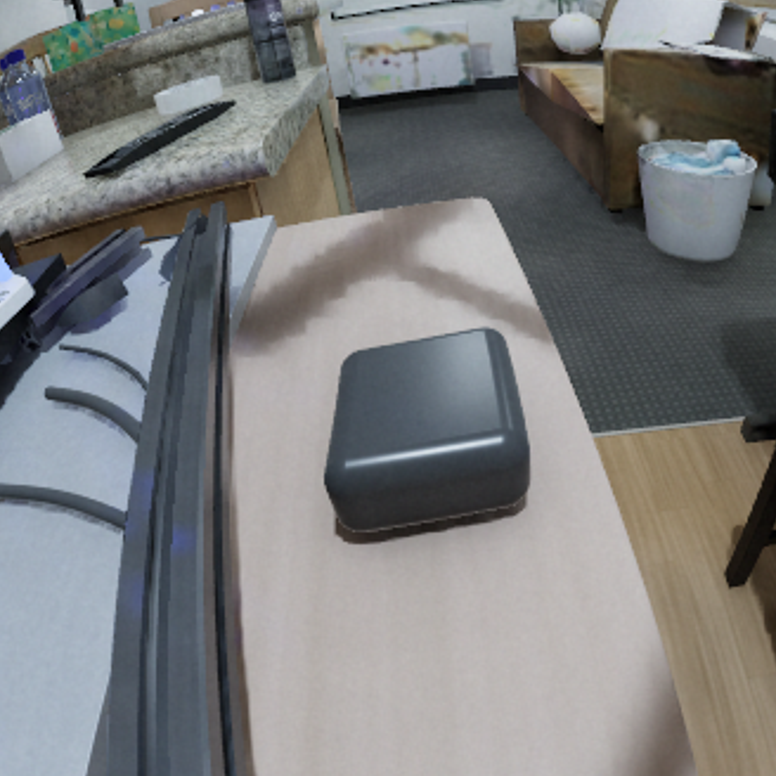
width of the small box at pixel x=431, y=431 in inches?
2.3 inches
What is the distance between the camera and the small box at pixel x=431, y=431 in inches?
6.9 inches
